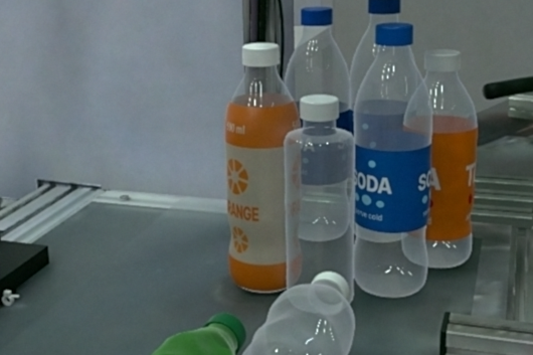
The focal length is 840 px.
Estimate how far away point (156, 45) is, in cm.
94.3
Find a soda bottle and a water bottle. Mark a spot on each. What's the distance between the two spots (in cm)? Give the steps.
Soda bottle: at (383, 203), depth ≈ 67.5 cm
Water bottle: at (308, 248), depth ≈ 66.4 cm
Difference in the image plane ≈ 7.1 cm
Depth difference = 67.5 - 66.4 = 1.1 cm
Straight-line distance = √(difference in the image plane² + depth difference²) = √(7.1² + 1.1²) = 7.2 cm
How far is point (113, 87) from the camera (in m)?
0.975
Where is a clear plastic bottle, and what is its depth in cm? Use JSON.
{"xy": [294, 351], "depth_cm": 50.9}
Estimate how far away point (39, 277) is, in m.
0.769
